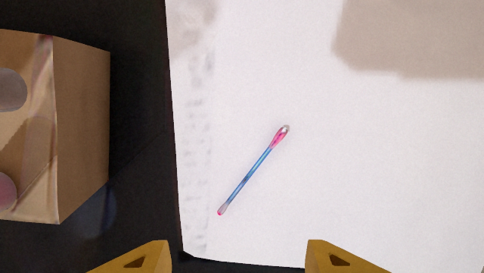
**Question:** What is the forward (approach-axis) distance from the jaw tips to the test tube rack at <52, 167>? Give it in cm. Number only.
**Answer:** 7.3

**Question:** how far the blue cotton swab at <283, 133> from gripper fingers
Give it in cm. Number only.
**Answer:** 14.7

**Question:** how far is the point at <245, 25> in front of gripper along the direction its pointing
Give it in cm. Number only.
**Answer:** 16.9

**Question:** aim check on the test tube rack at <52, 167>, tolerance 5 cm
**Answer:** no

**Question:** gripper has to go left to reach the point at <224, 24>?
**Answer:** yes

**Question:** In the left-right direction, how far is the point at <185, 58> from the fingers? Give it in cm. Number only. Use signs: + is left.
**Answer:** +3.7

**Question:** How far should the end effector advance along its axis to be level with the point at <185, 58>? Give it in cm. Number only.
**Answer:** 16.1

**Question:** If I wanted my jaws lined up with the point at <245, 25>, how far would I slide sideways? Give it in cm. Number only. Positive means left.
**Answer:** -0.3

